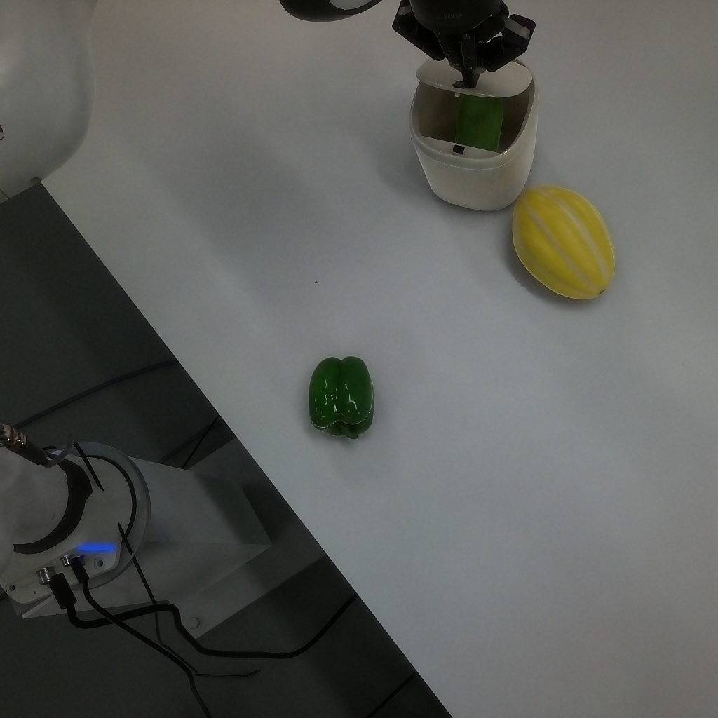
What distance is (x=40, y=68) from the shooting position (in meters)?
0.456

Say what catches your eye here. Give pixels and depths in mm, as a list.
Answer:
- yellow striped melon [578,246]: 853 mm
- dark green bell pepper [342,384]: 886 mm

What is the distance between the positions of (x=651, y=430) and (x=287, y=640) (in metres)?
1.037

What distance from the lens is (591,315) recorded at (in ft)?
3.007

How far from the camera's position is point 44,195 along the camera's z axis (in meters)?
2.032

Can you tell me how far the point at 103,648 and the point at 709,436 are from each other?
4.526 ft

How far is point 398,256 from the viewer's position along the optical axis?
981mm

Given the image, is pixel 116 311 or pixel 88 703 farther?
pixel 116 311

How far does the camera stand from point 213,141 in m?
1.074

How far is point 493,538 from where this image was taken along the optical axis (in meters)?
0.883

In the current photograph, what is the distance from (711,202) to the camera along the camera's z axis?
3.011ft

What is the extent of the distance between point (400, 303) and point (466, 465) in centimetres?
20.9

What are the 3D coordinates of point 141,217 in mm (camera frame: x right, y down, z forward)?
(-290, -189, 1070)

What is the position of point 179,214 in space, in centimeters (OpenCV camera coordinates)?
(-23.6, -19.1, 105.9)

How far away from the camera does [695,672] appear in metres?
0.812

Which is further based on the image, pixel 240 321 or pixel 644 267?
pixel 240 321

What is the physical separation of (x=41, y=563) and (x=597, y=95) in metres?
0.909
